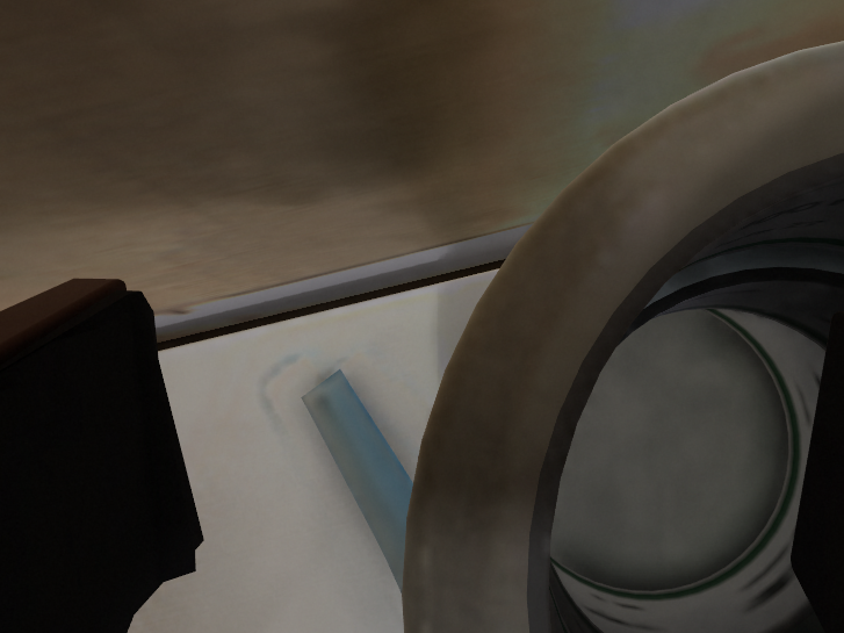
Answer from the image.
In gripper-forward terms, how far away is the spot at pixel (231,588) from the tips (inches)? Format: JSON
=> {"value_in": 4.2}
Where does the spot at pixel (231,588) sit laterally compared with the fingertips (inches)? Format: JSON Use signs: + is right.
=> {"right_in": -3.1}
